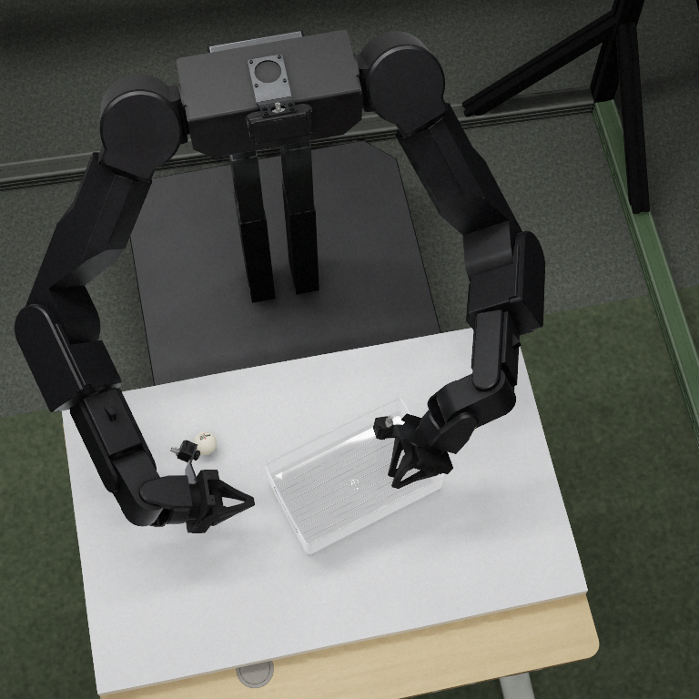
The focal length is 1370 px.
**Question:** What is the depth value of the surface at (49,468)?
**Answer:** 3.01 metres

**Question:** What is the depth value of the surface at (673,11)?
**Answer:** 3.48 metres

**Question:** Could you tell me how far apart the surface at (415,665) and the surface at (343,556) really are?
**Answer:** 0.21 metres

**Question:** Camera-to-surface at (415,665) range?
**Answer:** 2.20 metres

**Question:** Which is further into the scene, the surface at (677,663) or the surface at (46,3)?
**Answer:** the surface at (46,3)

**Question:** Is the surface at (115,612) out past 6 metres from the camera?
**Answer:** no

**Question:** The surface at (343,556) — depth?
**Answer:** 2.25 metres

